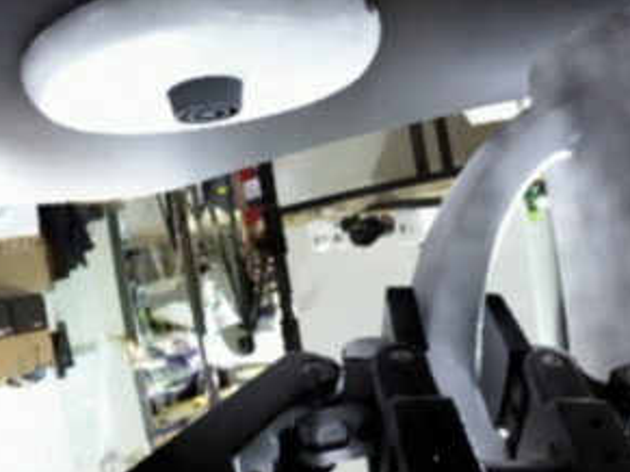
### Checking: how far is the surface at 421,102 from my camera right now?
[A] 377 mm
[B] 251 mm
[A] 377 mm

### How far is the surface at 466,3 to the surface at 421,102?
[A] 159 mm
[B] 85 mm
[A] 159 mm

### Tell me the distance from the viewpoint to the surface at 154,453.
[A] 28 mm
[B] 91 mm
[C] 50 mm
[B] 91 mm

